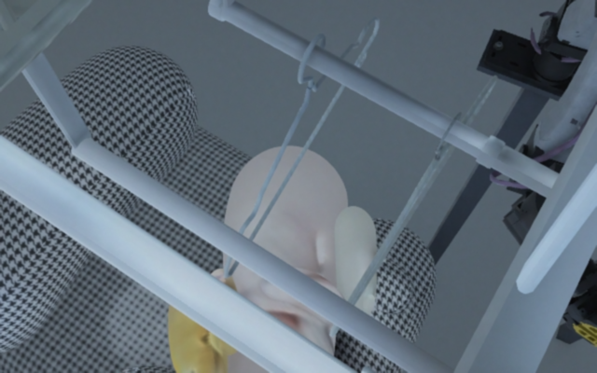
Estimate the camera's range to the grey wire hanger near (304, 58). Answer in inches. Roughly is fine. Just the number. 26
What is the depth value of the white drying rail near (531, 288), in inches? Roughly is fine. Just the number. 12
how far apart pixel (42, 98) and pixel (322, 287)
Answer in inches. Roughly is fine. Just the number. 11
How far off is pixel (592, 31) from whoever took this picture, in inches? Roughly is fine. Just the number. 31
